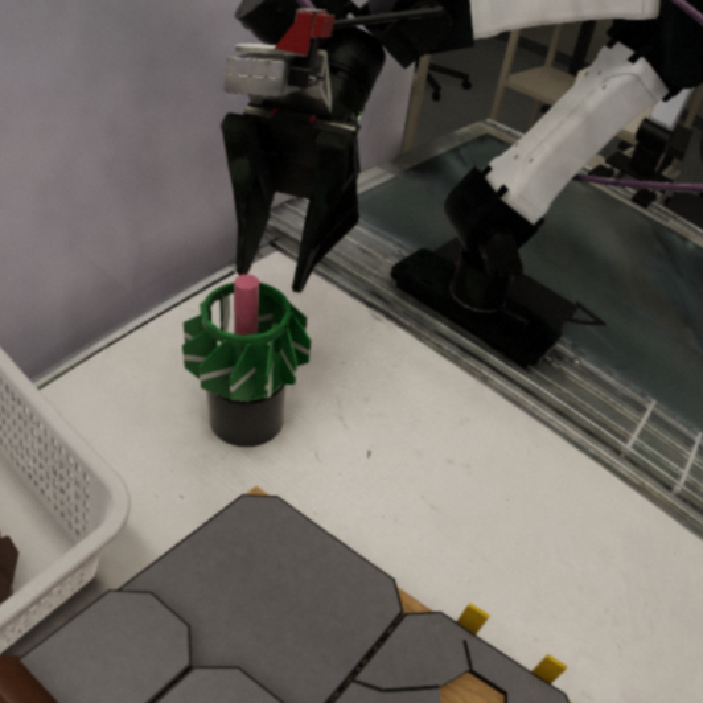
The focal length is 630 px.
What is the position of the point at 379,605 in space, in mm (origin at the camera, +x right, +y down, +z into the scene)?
(16, 142, 332)

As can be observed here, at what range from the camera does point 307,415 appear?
57.4 centimetres

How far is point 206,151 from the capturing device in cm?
67.0

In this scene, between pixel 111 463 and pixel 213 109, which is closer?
pixel 111 463

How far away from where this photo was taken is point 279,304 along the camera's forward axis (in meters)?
0.50

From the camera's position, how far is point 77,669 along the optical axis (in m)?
0.25

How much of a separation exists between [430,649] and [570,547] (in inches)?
9.39

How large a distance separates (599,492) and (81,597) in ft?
1.51

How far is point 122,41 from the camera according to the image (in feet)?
1.66

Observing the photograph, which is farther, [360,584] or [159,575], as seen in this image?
[360,584]

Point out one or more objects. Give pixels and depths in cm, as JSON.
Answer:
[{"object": "green finned rotor", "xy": [238, 368], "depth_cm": 45.6}, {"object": "black hollow cylinder", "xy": [262, 422], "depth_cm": 52.2}]

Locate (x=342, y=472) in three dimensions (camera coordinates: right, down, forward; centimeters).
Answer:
(-0.7, 10.4, 53.3)

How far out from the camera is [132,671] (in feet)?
0.84

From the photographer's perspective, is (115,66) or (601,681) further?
(115,66)

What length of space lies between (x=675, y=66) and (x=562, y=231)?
407 millimetres

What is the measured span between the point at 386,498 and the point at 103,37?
1.574ft

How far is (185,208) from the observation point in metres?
0.69

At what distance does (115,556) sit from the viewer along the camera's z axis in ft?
1.47
